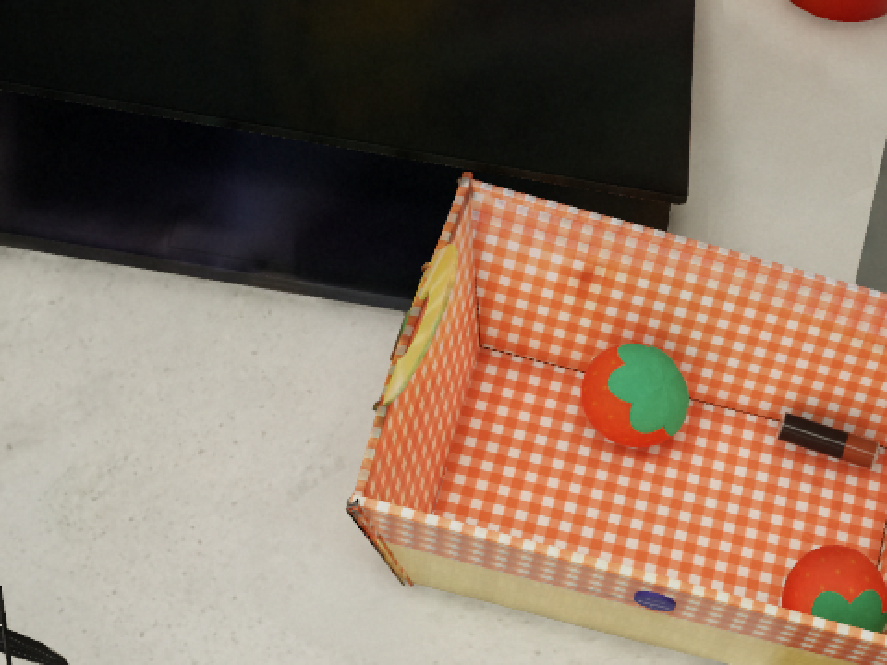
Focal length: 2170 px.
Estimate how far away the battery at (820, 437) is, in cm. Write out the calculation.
Physical span ~ 5.0 cm
Edges: (780, 425), (877, 456)
Apparent span = sqrt((877 - 780)**2 + (456 - 425)**2) = 102 px
Depth = focal length * physical span / apparent span = 2170 * 5.0 / 102 = 106.4 cm
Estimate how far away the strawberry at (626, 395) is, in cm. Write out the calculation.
Physical span ~ 5.2 cm
Edges: (580, 395), (689, 395)
Apparent span = 689 - 580 = 109 px
Depth = focal length * physical span / apparent span = 2170 * 5.2 / 109 = 103.5 cm
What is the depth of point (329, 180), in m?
1.099
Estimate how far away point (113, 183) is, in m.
1.081
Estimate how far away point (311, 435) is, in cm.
103.6
